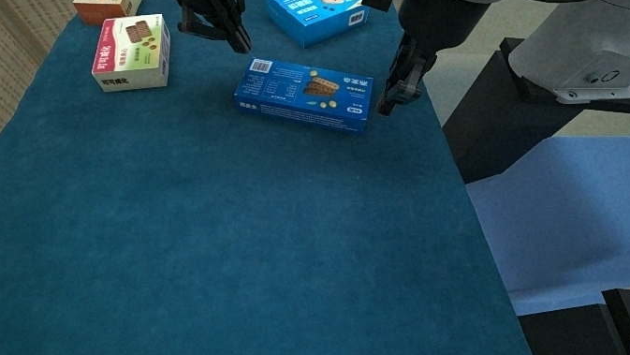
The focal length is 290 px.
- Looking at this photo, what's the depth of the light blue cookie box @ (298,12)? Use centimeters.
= 56.0
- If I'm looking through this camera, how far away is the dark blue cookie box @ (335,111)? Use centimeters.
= 44.6
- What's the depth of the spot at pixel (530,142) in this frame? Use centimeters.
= 66.3
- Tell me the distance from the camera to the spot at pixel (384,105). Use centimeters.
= 39.1
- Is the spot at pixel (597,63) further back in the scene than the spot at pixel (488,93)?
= nope
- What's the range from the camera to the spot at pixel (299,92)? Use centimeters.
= 46.1
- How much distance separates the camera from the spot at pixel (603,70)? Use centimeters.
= 51.5
